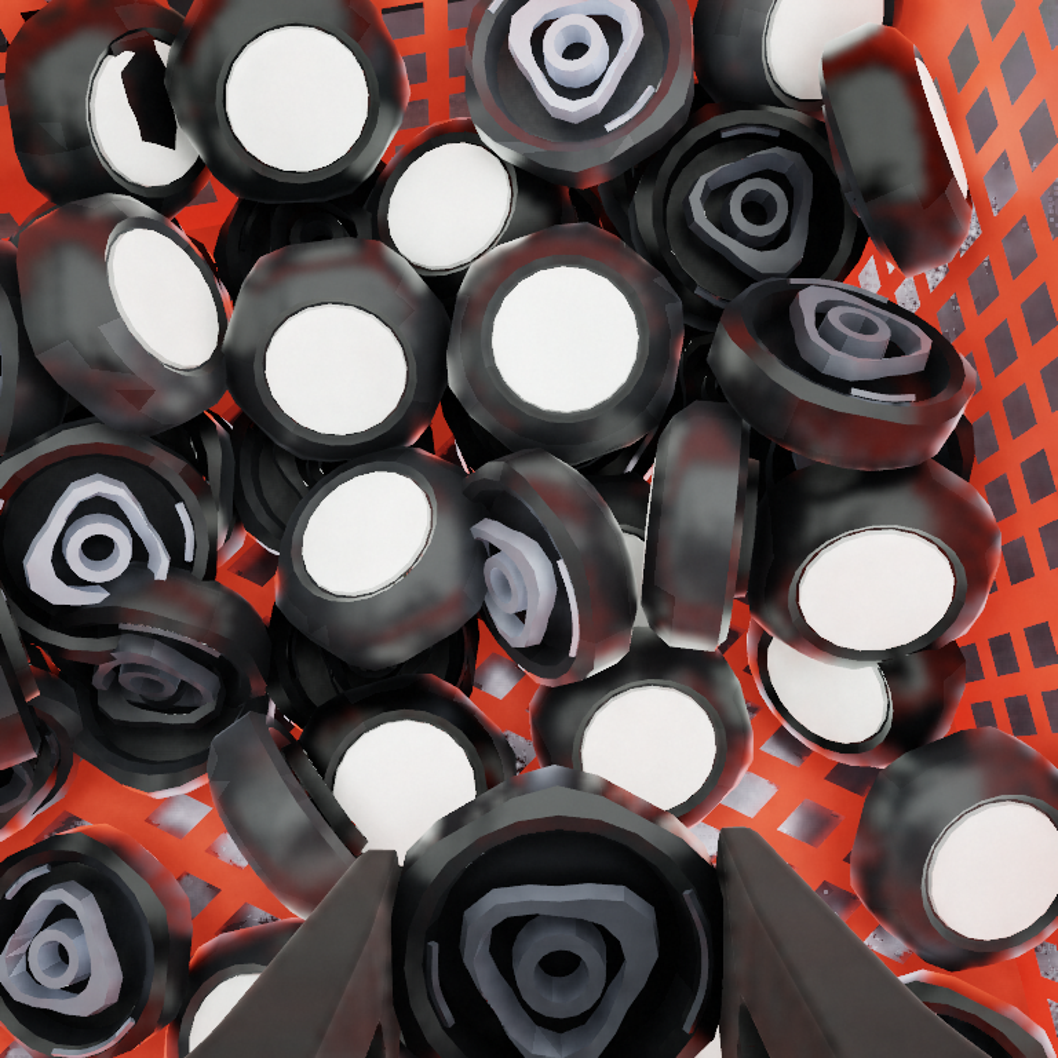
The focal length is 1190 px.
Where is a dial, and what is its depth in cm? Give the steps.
Pixel: (291, 104)
Opposite edges: (170, 101), (407, 101)
Size in the image = 407 - 170 = 237 px
Actual size: about 3.0 cm
Distance = focal length * actual size / size in the image = 1190 * 3.0 / 237 = 15.1 cm
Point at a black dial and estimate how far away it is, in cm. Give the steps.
Pixel: (772, 358)
Opposite edges: (717, 326), (957, 421)
Size in the image = sqrt((957 - 717)^2 + (421 - 326)^2) = 258 px
Actual size: about 2.9 cm
Distance = focal length * actual size / size in the image = 1190 * 2.9 / 258 = 13.4 cm
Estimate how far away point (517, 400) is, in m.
0.148
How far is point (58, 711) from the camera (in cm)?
15.7
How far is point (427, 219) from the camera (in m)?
0.161
